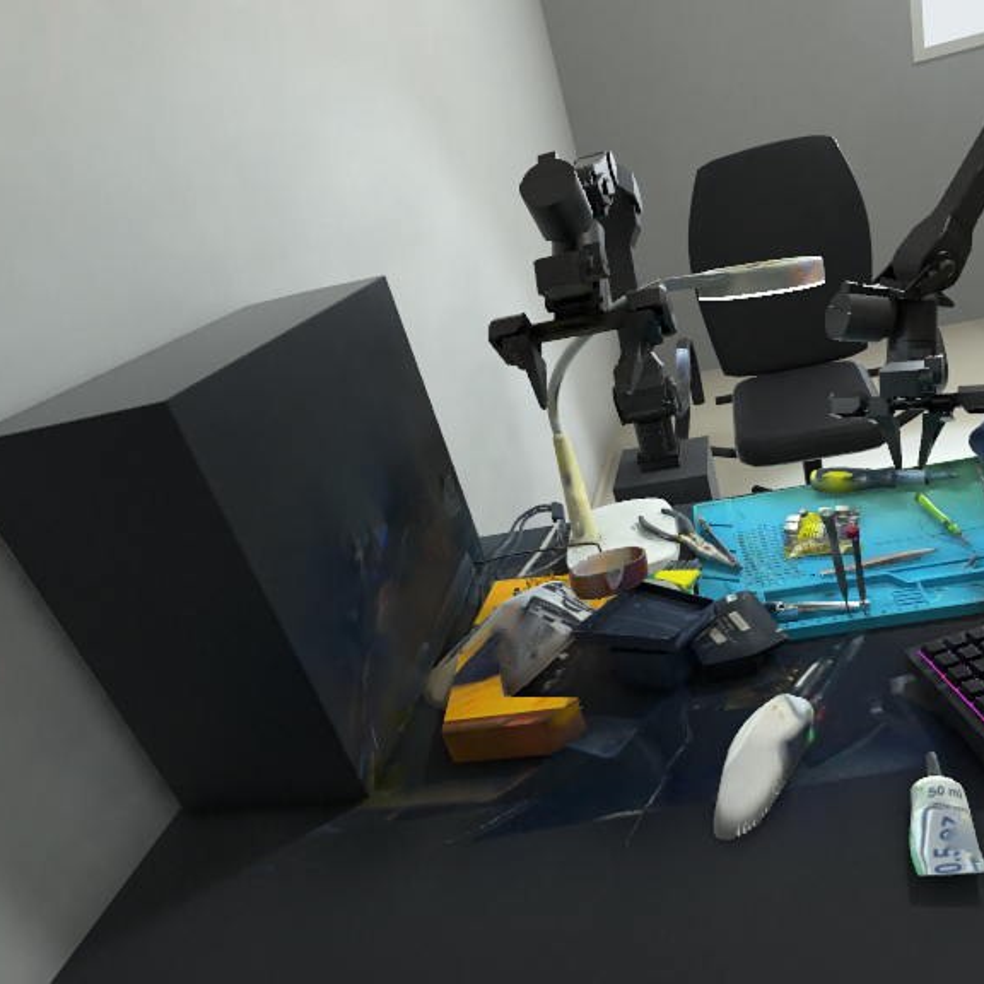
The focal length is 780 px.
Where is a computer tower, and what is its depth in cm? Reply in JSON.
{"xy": [195, 521], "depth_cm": 56.7}
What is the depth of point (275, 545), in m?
0.61
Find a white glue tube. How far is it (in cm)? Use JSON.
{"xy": [935, 831], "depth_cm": 51.0}
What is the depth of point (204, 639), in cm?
62.0
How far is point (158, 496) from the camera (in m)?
0.56
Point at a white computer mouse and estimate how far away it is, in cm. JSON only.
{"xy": [749, 771], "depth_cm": 58.2}
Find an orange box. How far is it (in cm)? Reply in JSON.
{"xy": [515, 725], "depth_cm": 66.9}
